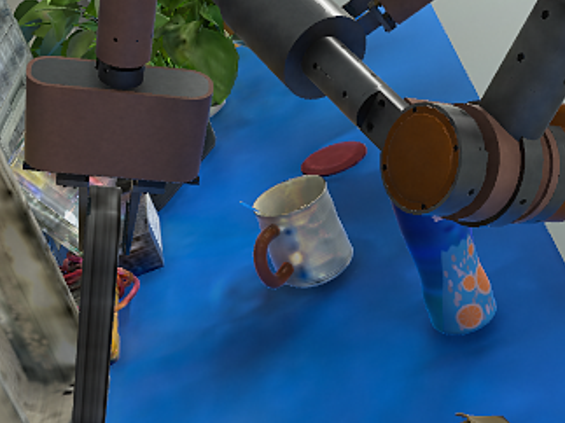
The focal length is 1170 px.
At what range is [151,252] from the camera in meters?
1.369

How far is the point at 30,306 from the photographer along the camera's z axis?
1159 mm

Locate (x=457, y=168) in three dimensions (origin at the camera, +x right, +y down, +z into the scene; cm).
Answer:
(9.3, -2.3, 62.6)

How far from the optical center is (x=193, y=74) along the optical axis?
0.945 m

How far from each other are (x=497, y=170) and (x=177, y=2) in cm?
107.9

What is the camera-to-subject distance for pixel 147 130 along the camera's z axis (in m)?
0.926

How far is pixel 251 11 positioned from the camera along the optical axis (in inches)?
29.11

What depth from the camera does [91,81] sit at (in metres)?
0.910

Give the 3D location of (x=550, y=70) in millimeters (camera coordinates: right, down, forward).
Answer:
(144, -76, 631)

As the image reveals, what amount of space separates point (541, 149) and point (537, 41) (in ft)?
0.210

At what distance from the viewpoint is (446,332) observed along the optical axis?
1.054m

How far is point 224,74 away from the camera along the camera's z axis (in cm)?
158.3
